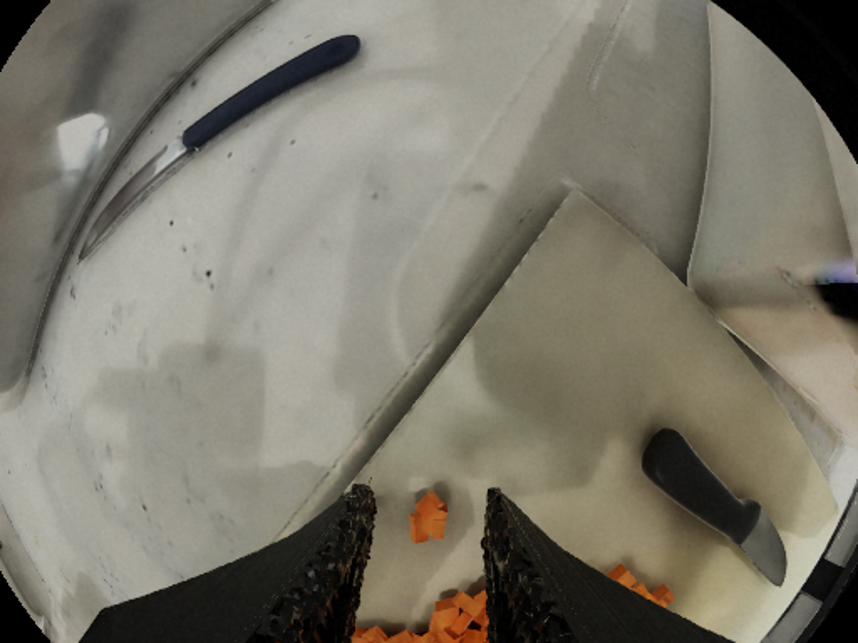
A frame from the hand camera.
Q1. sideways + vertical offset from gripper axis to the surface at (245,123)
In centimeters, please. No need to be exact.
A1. left 9 centimeters, up 13 centimeters

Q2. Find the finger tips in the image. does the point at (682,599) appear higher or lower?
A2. lower

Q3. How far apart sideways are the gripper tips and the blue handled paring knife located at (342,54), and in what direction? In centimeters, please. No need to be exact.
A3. left 4 centimeters

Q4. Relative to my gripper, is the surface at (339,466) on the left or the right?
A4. left

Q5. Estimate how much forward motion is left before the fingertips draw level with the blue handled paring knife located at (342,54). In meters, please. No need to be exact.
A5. approx. 0.07 meters

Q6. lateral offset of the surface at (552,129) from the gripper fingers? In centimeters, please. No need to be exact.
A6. right 5 centimeters

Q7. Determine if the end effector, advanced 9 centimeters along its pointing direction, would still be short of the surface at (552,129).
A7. no

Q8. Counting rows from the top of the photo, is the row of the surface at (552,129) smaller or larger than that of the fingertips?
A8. smaller

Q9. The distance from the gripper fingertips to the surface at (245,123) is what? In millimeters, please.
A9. approx. 174 millimeters

